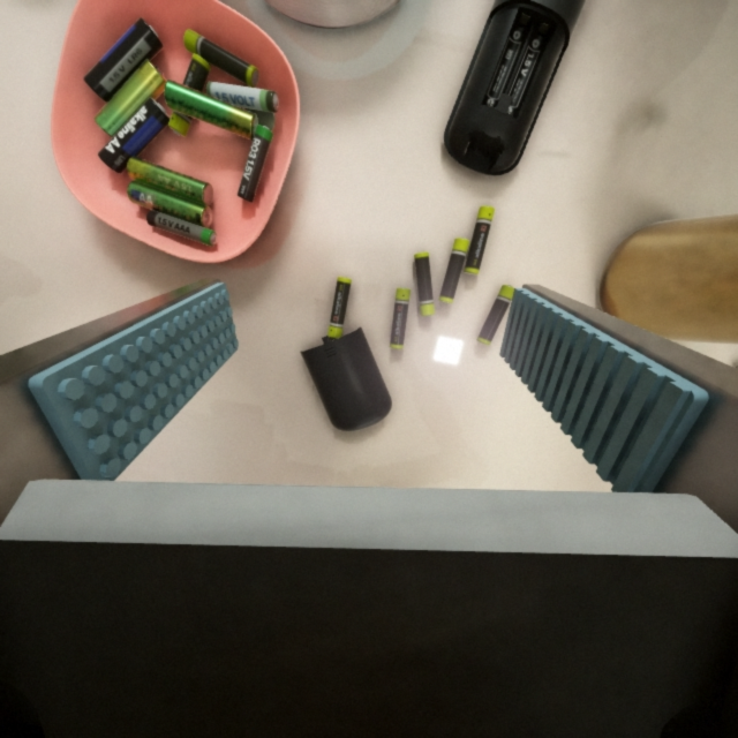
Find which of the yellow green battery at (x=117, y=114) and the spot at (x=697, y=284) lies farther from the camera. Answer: The yellow green battery at (x=117, y=114)
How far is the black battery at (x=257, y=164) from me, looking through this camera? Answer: Approximately 199 millimeters
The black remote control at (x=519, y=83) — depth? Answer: Approximately 190 millimeters
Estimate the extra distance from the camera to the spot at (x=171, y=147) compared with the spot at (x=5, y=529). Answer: Approximately 184 millimeters
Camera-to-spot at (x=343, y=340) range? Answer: Approximately 221 millimeters
